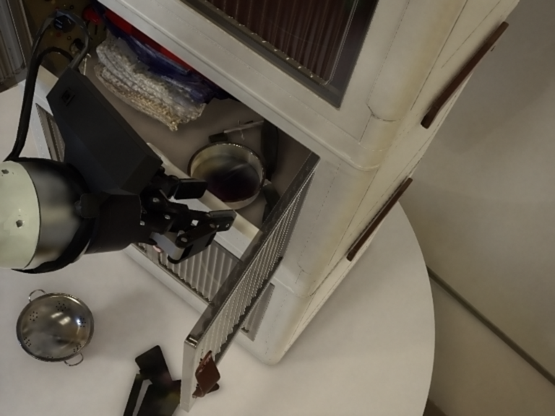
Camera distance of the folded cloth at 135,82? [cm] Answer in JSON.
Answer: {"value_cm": 75.8}
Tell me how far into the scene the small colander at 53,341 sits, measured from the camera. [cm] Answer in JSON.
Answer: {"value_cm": 89.1}
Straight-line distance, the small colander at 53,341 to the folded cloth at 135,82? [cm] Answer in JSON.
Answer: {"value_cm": 39.1}
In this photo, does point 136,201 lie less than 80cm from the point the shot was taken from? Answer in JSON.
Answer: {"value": true}
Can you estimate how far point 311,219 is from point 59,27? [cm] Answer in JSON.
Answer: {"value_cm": 40.3}
